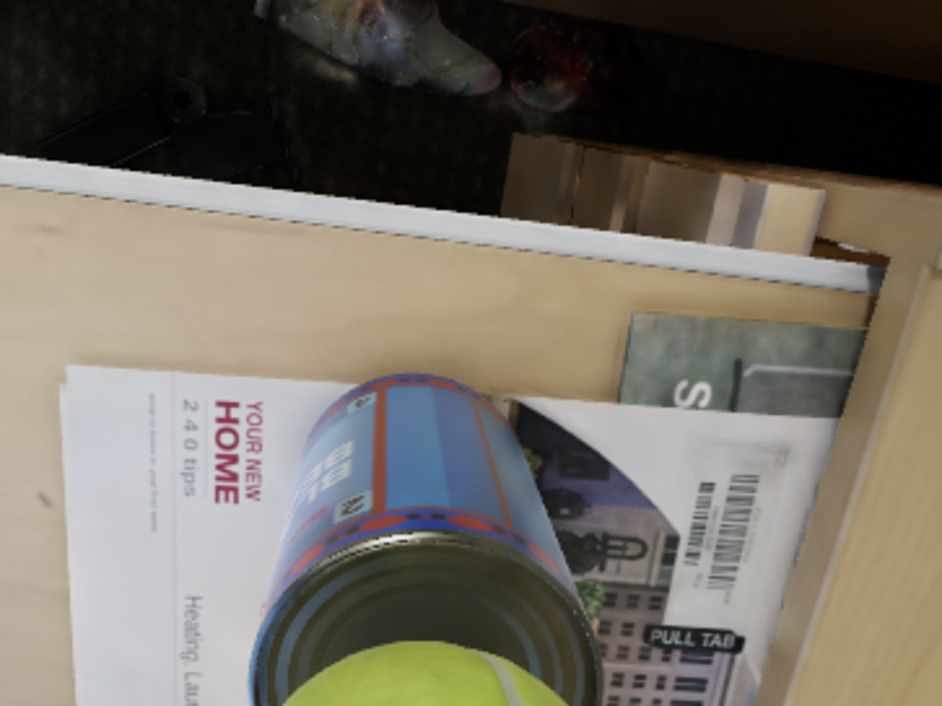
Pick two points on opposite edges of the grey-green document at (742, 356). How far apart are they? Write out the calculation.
Real size: about 3.0 cm
Edges: (738, 412), (745, 319)
Size in pixels = sqrt((745 - 738)^2 + (412 - 319)^2) = 93 px
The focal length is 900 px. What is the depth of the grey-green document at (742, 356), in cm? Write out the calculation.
Distance from the camera = focal length * real size / size in pixels = 900 * 3.0 / 93 = 29.0 cm
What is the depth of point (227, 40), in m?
0.902
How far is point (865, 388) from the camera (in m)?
0.261
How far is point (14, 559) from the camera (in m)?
0.307
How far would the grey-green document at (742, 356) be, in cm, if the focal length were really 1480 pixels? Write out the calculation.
Distance from the camera = focal length * real size / size in pixels = 1480 * 3.0 / 93 = 47.7 cm
